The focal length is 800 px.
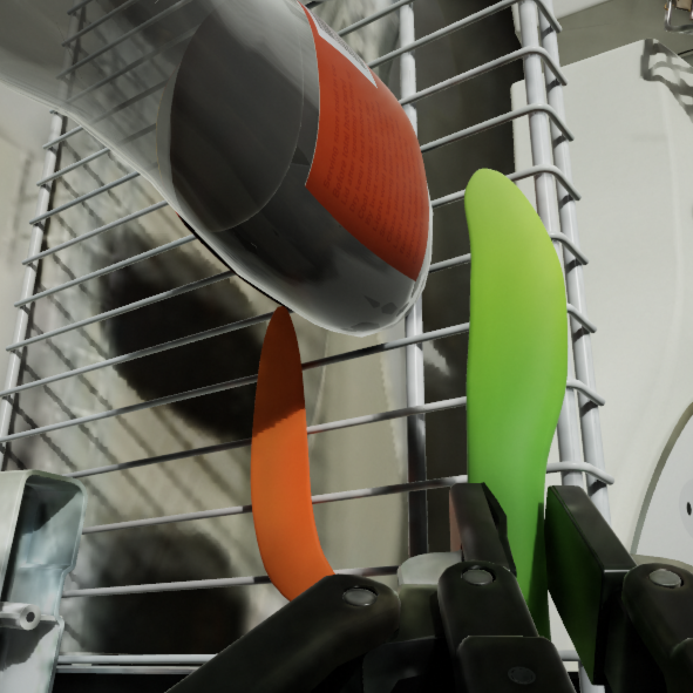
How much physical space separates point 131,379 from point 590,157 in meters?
0.339

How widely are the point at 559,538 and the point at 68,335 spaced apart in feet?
1.310

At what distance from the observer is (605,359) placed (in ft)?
1.517

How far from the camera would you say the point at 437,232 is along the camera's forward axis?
1.023 m

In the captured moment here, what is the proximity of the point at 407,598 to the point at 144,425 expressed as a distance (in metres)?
0.427

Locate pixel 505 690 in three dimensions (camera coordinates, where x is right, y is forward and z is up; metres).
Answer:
(0.018, 0.088, -0.038)

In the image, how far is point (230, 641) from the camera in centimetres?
55.3

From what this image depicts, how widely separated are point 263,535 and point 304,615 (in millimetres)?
162

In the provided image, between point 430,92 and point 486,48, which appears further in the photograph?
point 486,48

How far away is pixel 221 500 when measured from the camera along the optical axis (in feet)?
1.887

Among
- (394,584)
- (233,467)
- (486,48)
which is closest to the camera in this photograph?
(233,467)

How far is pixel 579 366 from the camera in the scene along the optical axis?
0.259 metres

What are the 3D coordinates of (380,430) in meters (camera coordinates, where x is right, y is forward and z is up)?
(0.034, 0.792, -0.084)

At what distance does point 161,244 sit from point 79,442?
0.167m

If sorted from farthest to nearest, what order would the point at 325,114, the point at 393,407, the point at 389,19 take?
the point at 389,19 → the point at 393,407 → the point at 325,114

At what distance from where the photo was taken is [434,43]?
3.801 ft

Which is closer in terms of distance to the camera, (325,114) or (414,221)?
(325,114)

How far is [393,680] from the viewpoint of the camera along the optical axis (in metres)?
0.113

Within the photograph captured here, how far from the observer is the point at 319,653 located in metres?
0.103

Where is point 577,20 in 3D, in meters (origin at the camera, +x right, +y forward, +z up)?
(0.166, 0.575, 0.234)

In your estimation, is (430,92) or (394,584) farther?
(394,584)

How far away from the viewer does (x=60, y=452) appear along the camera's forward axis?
18.38 inches

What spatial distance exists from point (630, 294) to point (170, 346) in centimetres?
28.3
